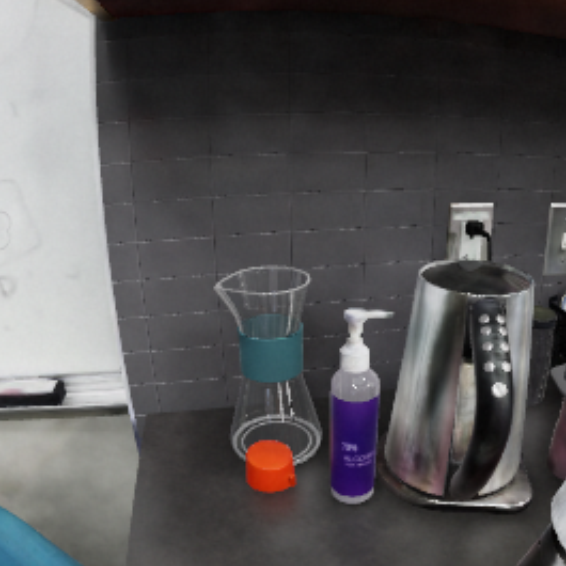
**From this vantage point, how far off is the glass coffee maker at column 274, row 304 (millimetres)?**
532 mm, roughly.

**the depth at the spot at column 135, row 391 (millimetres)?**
It's roughly 690 mm from the lens.

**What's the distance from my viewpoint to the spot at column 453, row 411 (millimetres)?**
Close to 468 mm.

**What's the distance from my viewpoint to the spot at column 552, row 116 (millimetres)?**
That's 642 mm.

